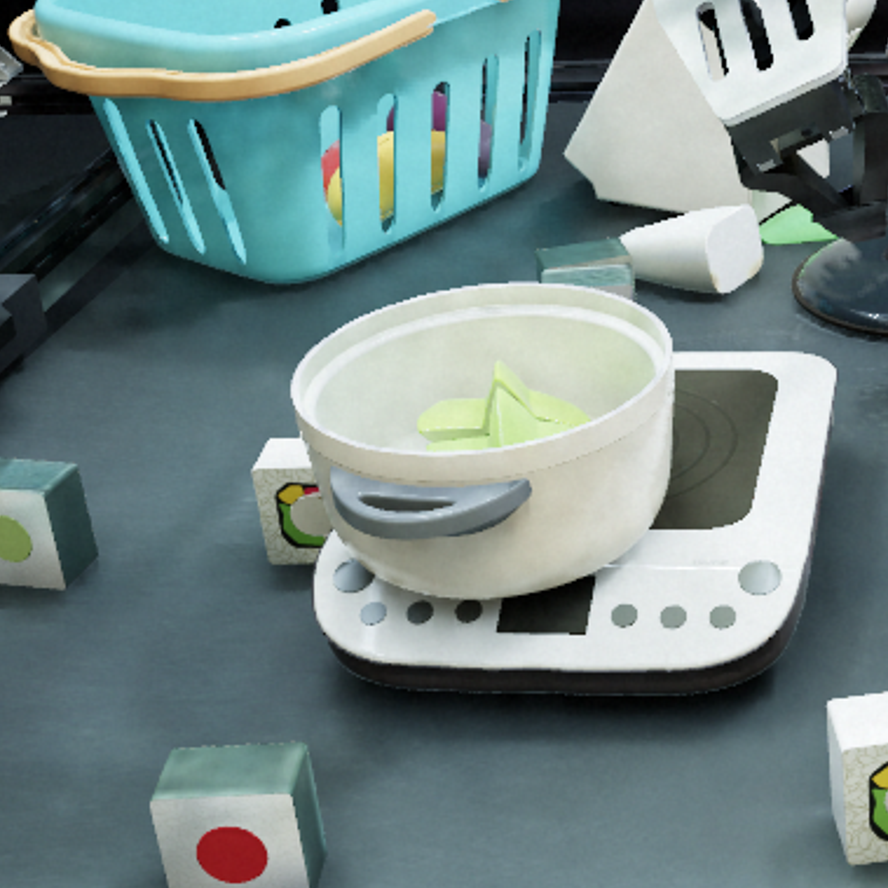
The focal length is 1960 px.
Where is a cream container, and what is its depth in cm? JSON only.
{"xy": [497, 507], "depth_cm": 54.5}
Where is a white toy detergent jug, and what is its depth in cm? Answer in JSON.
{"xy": [661, 254], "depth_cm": 85.4}
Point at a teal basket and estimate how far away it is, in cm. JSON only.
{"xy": [197, 45], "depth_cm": 81.5}
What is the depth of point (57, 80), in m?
0.843
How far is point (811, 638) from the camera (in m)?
0.613
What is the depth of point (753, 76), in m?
0.591
